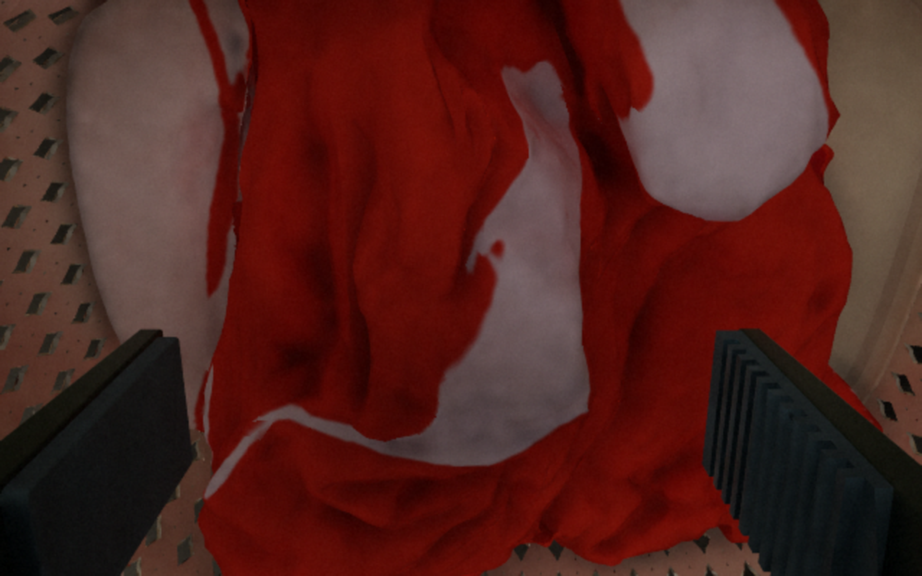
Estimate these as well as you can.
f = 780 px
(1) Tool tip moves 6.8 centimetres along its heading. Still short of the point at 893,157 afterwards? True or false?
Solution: True.
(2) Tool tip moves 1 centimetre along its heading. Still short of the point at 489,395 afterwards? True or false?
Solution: True.
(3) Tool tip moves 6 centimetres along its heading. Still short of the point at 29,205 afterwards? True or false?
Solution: True.
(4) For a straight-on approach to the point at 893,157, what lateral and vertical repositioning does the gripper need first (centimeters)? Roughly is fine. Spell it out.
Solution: Right thirteen centimetres / up two centimetres.
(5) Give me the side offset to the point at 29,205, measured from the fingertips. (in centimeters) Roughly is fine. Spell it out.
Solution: Left eleven centimetres.
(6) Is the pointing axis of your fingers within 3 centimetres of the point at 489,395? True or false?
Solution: True.
